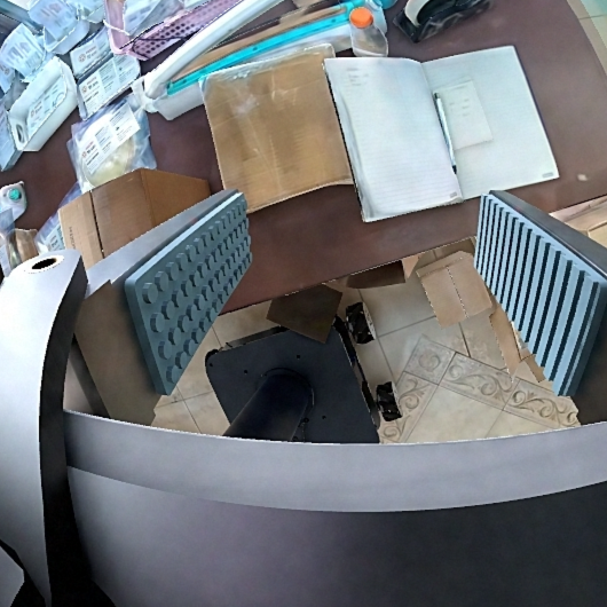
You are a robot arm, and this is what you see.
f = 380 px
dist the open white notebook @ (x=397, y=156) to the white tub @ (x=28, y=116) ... 0.881 m
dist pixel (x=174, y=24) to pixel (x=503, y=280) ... 0.712 m
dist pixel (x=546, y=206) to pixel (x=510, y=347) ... 0.708 m
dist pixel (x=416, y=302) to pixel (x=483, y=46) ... 0.952 m
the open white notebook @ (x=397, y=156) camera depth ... 0.491 m
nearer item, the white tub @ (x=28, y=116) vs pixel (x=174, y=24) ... pixel (x=174, y=24)
